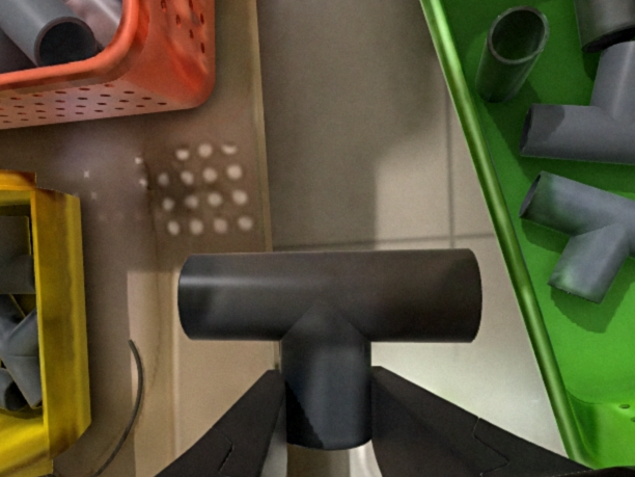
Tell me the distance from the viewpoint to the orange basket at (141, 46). Approximately 148 millimeters.
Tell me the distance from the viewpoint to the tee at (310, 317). Approximately 95 millimeters.
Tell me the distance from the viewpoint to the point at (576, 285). Approximately 220 millimeters.
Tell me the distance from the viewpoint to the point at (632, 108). Approximately 217 millimeters.
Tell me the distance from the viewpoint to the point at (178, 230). Approximately 227 millimeters.
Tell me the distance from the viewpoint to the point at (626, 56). Approximately 219 millimeters.
